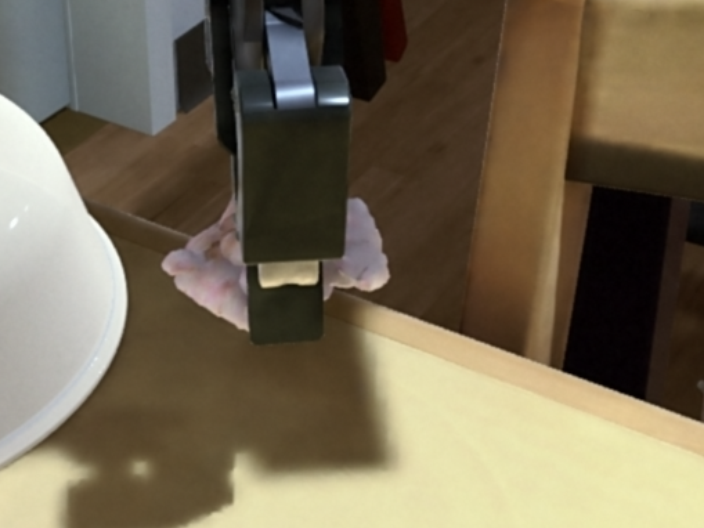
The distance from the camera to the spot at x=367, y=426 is 54.0 cm.
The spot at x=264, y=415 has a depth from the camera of 54.3 cm.
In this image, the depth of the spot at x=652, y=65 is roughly 58.0 cm.
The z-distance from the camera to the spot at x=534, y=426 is 54.1 cm.
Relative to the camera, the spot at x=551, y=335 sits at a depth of 64.8 cm.
